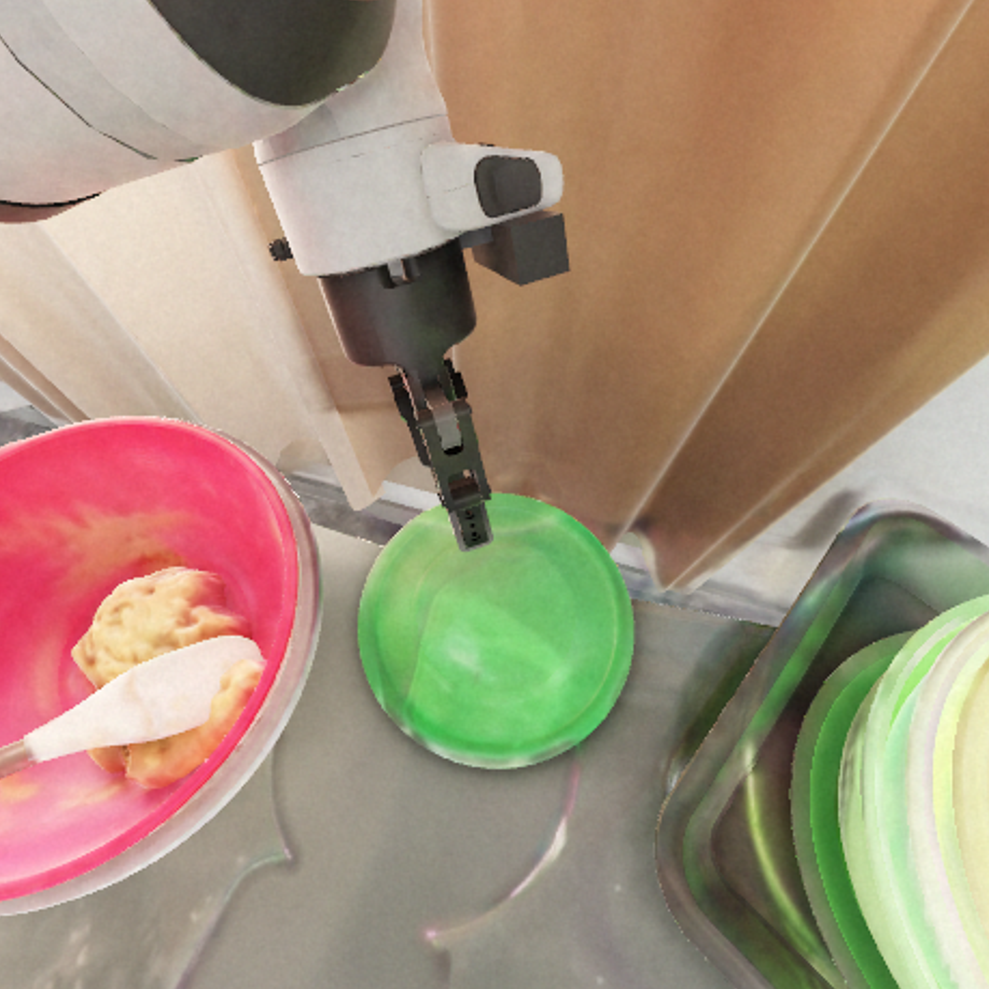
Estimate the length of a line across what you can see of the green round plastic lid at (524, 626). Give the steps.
Actual span ≈ 19.3 cm
Edges: (362, 659), (630, 605)
Apparent span = √((630 - 362)² + (659 - 605)²) = 273 px
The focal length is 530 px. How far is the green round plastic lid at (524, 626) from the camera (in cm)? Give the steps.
Distance = focal length × actual span / apparent span = 530 × 19.3 / 273 = 37.5 cm
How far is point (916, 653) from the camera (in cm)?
28.1
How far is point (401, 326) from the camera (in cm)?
25.4
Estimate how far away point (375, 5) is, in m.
0.159
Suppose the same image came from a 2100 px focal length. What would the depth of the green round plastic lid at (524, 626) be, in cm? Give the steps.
Distance = focal length × actual span / apparent span = 2100 × 19.3 / 273 = 148.5 cm
